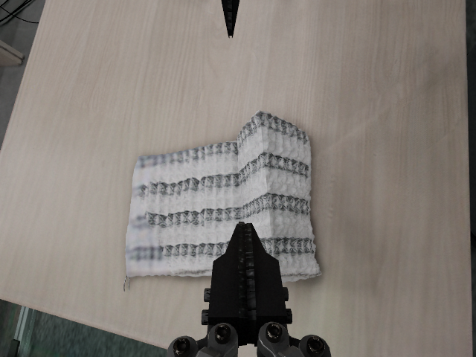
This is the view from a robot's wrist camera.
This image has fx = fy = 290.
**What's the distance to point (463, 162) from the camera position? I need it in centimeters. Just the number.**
25.0

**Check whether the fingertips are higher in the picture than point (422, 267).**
yes

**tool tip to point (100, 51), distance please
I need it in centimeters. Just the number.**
39.8

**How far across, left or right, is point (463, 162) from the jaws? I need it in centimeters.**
18.9 to the right

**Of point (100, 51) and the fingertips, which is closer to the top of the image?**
point (100, 51)

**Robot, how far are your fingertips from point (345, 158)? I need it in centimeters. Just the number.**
16.3

